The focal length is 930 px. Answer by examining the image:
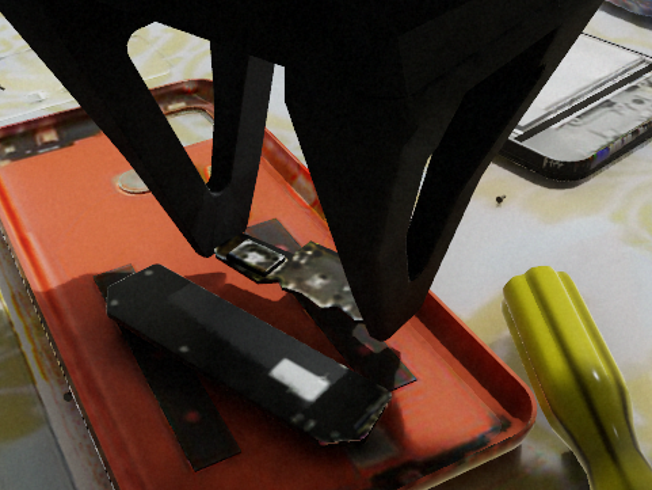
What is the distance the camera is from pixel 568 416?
0.174 meters

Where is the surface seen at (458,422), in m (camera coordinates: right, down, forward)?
(0.026, 0.035, 0.187)

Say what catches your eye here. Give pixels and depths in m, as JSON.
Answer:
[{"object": "yellow screwdriver", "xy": [560, 341], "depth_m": 0.184}]

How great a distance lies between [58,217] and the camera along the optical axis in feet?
0.805

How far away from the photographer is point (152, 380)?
196 mm

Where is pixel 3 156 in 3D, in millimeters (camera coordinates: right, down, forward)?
(-95, -26, 271)

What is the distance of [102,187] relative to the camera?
0.841ft

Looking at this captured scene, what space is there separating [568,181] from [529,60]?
4.04 inches

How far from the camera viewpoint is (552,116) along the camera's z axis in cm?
27.4

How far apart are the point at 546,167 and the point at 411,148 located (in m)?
0.134

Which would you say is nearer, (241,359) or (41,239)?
(241,359)

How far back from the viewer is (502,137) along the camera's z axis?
176 mm

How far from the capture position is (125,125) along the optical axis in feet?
0.589

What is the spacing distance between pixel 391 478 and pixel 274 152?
11.5 cm

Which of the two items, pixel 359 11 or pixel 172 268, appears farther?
pixel 172 268

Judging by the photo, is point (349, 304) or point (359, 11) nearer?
point (359, 11)

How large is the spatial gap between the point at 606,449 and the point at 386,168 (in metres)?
0.071

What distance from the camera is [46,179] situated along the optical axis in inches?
10.24
